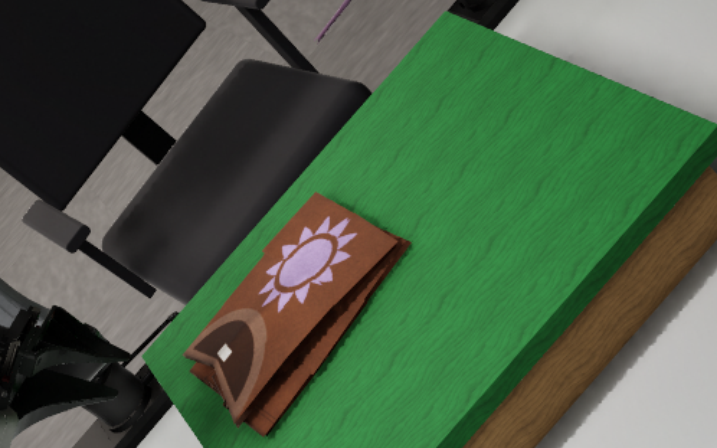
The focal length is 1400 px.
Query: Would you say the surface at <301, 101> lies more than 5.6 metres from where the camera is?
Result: No
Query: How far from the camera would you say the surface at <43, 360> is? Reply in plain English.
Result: 1.15 metres, roughly.
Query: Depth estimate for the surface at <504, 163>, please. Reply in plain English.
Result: 1.24 metres or so.
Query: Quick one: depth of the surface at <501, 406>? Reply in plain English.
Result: 1.11 metres from the camera.
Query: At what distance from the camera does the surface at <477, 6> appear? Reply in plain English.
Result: Maybe 1.57 metres.
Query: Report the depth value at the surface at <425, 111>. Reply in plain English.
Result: Depth: 1.38 metres.
